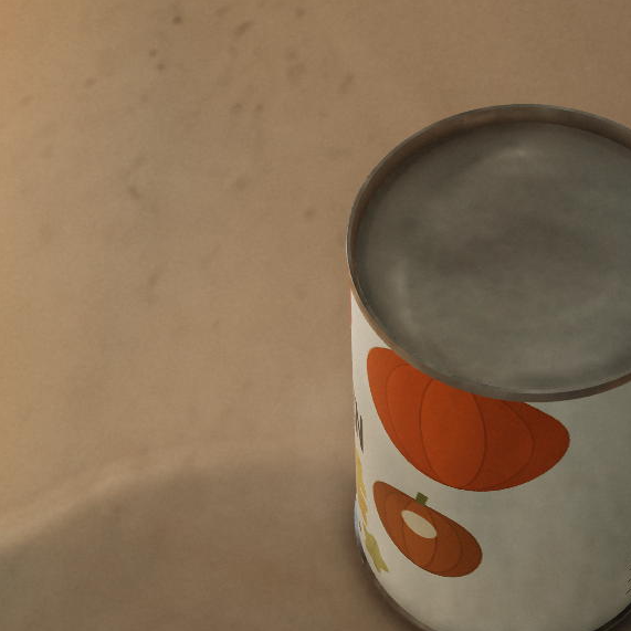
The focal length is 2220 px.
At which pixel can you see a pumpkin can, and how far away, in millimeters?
(500, 348), 445 millimeters

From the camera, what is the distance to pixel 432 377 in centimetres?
44.0

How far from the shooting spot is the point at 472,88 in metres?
0.629

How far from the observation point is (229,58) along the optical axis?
25.17 inches

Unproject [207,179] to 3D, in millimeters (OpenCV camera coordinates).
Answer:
(-30, -38, 613)

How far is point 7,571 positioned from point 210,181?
0.429 feet

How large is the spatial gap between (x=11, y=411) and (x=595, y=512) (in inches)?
6.52

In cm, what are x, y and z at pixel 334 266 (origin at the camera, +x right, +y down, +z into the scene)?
(0.5, -1.3, 59.4)

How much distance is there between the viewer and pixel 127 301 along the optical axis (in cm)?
58.9

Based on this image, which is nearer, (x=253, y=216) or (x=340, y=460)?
(x=340, y=460)

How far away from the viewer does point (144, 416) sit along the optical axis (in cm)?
56.8

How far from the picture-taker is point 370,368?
18.25 inches

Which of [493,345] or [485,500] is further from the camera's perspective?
[485,500]

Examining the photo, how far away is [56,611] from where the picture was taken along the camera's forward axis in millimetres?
535

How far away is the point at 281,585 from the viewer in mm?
538

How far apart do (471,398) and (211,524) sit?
127 mm

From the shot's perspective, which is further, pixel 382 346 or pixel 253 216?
pixel 253 216

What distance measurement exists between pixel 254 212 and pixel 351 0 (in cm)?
8.3
